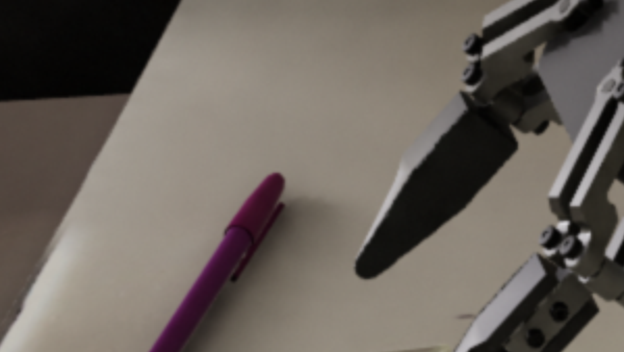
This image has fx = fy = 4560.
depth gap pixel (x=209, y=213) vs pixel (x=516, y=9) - 0.21 metres
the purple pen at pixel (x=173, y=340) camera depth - 1.44 metres
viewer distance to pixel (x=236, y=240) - 1.48 metres
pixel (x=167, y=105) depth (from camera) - 1.59 metres
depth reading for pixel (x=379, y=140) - 1.54 metres
